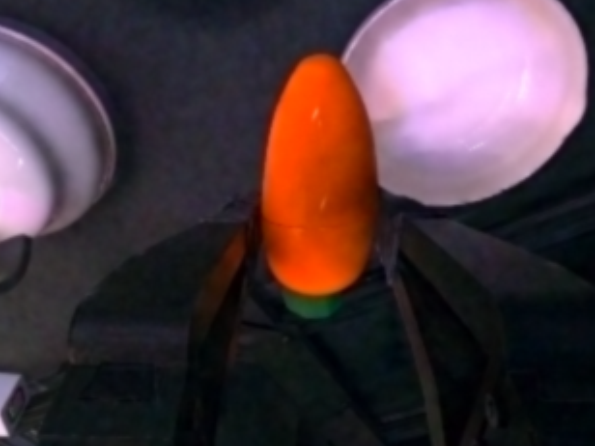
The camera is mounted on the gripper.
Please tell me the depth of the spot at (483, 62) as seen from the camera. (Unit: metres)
0.233
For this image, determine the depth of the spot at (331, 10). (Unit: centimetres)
21.9
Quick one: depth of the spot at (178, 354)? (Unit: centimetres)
7.5
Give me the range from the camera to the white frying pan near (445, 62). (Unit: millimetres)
233
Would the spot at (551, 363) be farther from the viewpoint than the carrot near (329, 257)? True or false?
False.
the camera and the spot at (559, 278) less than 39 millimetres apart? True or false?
False.
